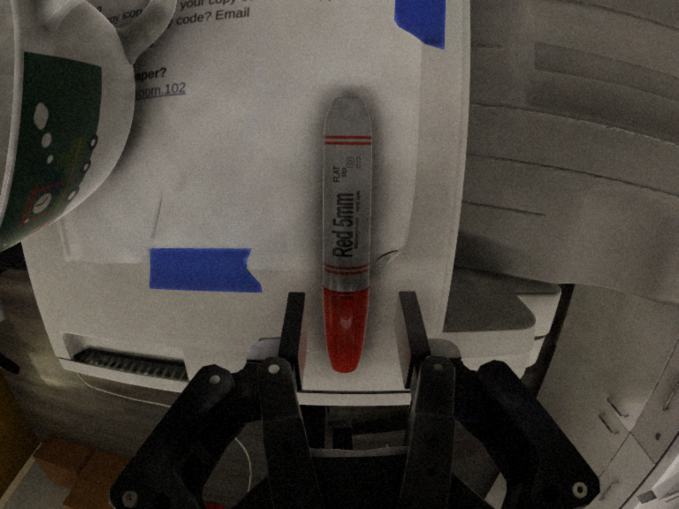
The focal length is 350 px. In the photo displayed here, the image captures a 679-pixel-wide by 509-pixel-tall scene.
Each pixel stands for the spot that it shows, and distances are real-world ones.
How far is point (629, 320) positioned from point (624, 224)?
1.016 m

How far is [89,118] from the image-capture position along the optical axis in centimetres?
9.6

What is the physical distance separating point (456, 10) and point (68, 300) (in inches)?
11.01

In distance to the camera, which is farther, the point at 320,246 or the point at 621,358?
the point at 621,358

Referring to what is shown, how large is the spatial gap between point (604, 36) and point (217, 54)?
263mm

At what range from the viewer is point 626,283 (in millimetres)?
219

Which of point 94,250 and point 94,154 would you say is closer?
point 94,154

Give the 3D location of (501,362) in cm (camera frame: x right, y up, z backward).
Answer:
(5.5, -3.7, -10.6)

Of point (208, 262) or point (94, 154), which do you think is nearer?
point (94, 154)

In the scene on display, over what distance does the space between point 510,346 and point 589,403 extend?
1.279 m

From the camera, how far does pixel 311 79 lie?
14.2 centimetres

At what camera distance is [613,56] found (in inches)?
6.81

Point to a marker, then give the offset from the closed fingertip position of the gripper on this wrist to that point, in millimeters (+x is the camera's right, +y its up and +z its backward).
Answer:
[348, 201], offset (-2, 46, 8)

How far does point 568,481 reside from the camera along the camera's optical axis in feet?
0.220

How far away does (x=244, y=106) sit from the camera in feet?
0.479

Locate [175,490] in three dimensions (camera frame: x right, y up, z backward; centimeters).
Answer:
(-4.3, -6.1, -6.9)

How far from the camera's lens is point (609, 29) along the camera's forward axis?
6.42 inches

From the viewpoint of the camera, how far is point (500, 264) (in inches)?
9.90
